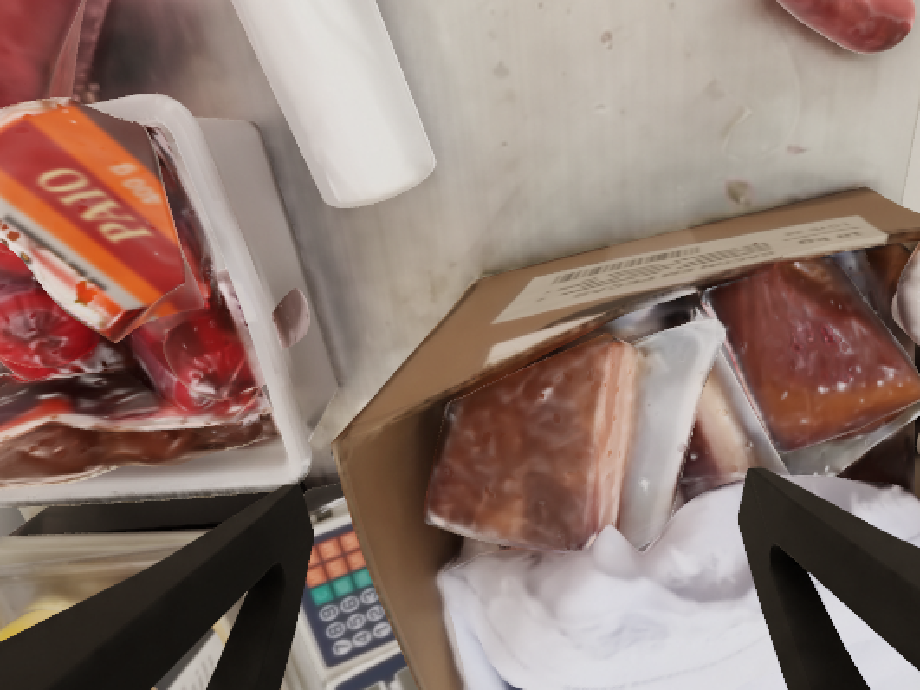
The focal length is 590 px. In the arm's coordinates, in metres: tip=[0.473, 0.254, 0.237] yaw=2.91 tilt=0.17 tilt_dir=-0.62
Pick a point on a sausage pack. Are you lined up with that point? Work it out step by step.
Sausage pack: at (99, 189)
Going straight down, the gripper lands at: (586, 213)
Error right in the image: about -0.179 m
Error up in the image: about 0.041 m
Image right, in the arm's axes = (cos(yaw), sin(yaw)) = (cos(2.91), sin(2.91)) = (-0.973, 0.230)
Image up, in the arm's axes = (-sin(yaw), cos(yaw)) = (-0.230, -0.973)
Move = error right * image right + error up * image up = -0.179 * (-0.973, 0.230) + 0.041 * (-0.230, -0.973) = (0.165, -0.081) m
Target = tip + move = (0.473, 0.254) + (0.165, -0.081) = (0.638, 0.173) m
Length of the move = sqrt(0.165^2 + (-0.081)^2) = 0.184 m
Lined up (within 0.02 m)? 0.184 >= 0.02, so no
